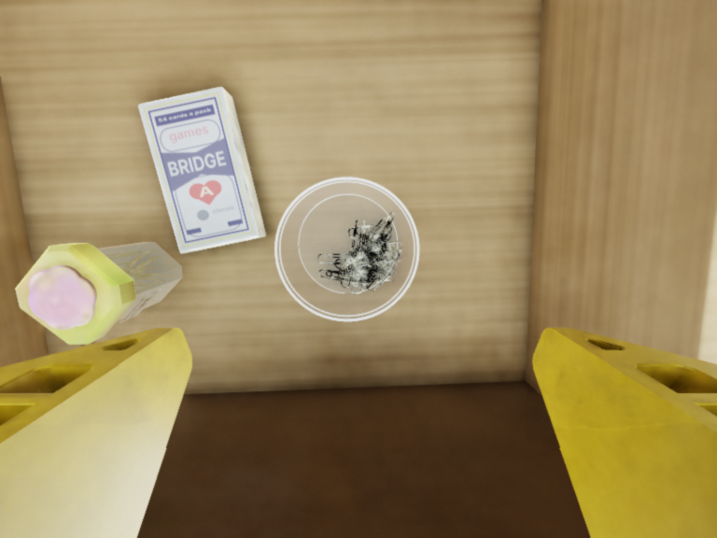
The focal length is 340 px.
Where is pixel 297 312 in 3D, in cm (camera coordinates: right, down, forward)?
(-4.6, 3.3, 25.8)

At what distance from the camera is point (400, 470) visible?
0.588ft

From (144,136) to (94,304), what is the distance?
0.126 metres

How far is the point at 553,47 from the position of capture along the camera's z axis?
0.218 metres

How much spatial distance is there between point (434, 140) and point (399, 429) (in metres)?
0.194

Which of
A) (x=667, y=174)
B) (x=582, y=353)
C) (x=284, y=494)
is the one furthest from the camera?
(x=284, y=494)

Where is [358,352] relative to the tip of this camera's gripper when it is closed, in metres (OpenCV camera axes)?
(-0.001, 0.044, 0.172)

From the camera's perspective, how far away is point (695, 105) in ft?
0.426

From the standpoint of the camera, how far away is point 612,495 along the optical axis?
0.218 feet

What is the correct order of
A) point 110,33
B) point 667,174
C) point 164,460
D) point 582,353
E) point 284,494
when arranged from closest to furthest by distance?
point 582,353, point 667,174, point 284,494, point 164,460, point 110,33

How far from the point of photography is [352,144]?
0.789 ft

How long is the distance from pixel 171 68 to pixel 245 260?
0.137 m

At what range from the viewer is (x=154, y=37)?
22.8cm

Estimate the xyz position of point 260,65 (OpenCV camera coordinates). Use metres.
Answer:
(-0.066, -0.137, 0.232)

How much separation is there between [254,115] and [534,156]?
7.83 inches

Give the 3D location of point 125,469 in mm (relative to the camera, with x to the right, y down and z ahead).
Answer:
(-47, 40, 69)

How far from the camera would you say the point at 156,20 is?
0.743ft

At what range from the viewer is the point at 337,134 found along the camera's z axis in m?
0.239

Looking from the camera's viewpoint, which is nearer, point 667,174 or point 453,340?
point 667,174

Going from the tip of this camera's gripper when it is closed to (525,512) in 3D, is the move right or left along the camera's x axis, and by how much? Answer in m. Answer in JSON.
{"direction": "right", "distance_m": 0.073}

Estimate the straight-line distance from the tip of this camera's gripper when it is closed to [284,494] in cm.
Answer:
12.2

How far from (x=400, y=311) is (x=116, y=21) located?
27.6cm

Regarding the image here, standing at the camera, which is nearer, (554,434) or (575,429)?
(575,429)

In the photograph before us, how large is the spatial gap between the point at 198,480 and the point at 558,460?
7.46 inches

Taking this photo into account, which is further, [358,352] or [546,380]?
[358,352]

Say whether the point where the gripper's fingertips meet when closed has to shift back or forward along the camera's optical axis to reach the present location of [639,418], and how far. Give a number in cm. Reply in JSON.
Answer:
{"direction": "back", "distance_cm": 3.1}

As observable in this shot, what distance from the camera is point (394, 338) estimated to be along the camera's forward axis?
0.262 meters
